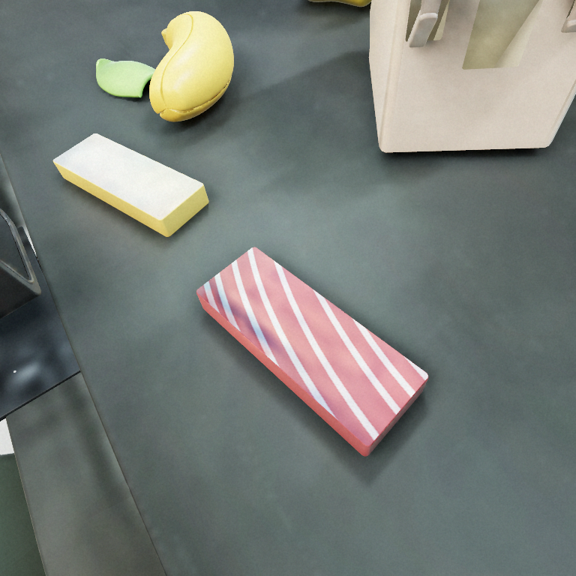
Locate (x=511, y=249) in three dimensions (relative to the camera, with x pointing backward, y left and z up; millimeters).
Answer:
(-157, -85, 15)

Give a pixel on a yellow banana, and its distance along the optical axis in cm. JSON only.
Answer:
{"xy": [204, 73], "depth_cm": 20.9}

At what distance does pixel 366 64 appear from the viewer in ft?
0.819

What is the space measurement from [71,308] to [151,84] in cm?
12.0

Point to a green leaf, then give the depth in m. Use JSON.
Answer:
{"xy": [112, 81], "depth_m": 0.250}

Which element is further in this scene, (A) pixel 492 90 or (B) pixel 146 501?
(A) pixel 492 90

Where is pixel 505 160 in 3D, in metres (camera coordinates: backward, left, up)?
(-0.188, -0.099, 0.058)

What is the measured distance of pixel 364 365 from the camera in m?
0.122

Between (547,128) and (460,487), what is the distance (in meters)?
0.150

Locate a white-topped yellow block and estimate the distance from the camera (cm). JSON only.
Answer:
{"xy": [175, 203], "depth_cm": 17.3}

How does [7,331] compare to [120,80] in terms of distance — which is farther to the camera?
[120,80]

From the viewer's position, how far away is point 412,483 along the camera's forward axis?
0.113 meters

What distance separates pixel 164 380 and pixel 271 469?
0.151ft

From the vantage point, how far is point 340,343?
127mm

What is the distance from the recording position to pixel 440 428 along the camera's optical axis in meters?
0.121

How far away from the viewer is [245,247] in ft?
0.556

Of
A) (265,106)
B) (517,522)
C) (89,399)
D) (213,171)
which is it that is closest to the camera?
(517,522)

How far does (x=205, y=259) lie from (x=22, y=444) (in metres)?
0.087

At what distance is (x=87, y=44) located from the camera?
11.86 inches

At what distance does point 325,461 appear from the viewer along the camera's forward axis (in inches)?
4.64

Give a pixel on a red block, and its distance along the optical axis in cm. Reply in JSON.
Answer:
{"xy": [313, 355], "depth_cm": 12.6}
